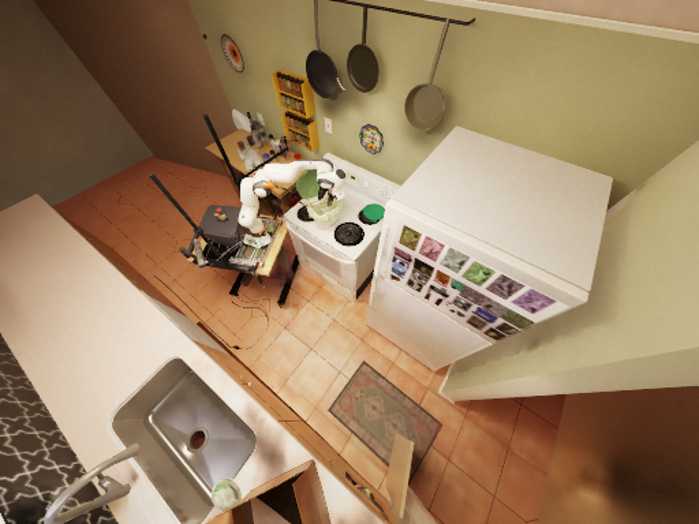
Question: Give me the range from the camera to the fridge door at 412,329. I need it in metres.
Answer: 1.71 meters

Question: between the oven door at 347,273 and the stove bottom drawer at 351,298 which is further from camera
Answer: The stove bottom drawer

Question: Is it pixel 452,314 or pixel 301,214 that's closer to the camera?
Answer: Pixel 452,314

